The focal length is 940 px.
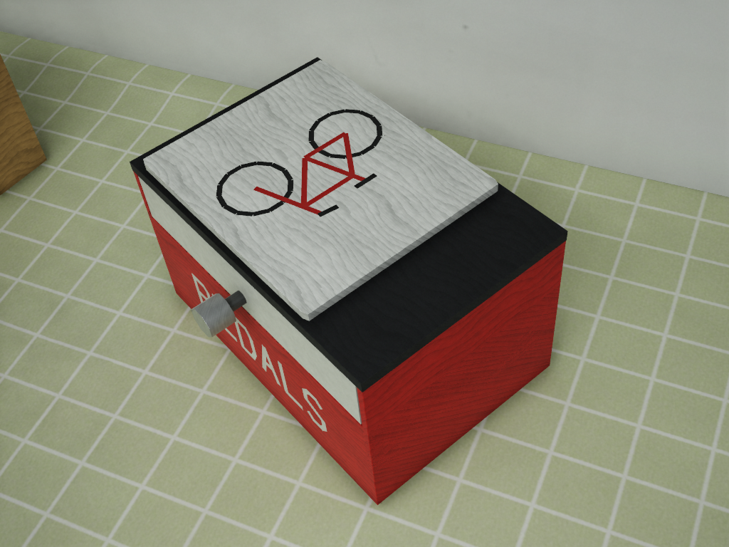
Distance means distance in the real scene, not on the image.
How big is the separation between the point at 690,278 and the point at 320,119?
29.5cm

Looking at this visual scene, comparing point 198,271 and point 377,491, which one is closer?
point 377,491

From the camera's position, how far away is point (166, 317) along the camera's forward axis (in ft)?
2.300

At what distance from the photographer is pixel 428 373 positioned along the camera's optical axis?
531mm

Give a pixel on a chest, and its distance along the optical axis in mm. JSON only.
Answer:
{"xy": [453, 366], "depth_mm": 546}

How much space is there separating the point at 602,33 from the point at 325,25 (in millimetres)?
230

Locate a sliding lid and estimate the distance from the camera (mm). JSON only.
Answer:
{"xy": [258, 176], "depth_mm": 586}

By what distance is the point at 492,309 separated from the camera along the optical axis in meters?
0.538

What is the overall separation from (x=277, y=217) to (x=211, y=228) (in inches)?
1.59

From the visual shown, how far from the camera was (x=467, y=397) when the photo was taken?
585mm

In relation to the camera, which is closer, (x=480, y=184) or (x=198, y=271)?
(x=480, y=184)

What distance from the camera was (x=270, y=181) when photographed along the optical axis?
58.2cm

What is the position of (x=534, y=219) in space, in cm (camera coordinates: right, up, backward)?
(10.0, 3.2, -55.2)

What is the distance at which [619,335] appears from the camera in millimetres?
659

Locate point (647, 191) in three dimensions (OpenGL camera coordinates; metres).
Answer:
(0.224, 0.064, -0.744)

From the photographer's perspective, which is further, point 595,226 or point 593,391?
point 595,226

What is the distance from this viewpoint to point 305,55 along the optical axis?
811 millimetres

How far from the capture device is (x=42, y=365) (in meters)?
0.680

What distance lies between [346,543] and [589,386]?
195 millimetres
